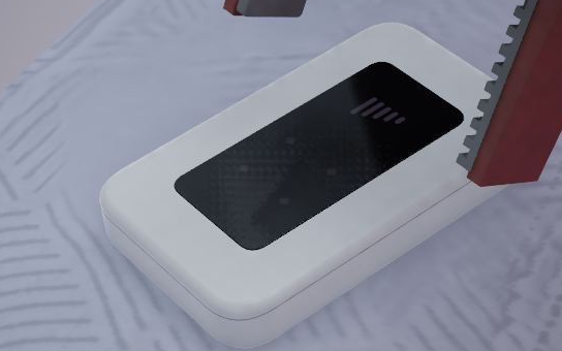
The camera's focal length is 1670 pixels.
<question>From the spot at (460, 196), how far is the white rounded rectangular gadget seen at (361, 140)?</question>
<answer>Best guess: 2.7 cm.</answer>
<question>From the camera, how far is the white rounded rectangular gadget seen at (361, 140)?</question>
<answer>It's 39.1 cm away.</answer>
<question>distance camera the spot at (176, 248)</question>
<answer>It's roughly 37.0 cm from the lens.</answer>
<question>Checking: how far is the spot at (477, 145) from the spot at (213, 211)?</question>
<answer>I'd say 7.5 cm.</answer>
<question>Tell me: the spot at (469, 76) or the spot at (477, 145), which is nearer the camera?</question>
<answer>The spot at (477, 145), I think.</answer>
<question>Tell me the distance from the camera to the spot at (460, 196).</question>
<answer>38.3 cm or so.</answer>
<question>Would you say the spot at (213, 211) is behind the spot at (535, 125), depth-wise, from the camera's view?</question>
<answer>Yes.</answer>
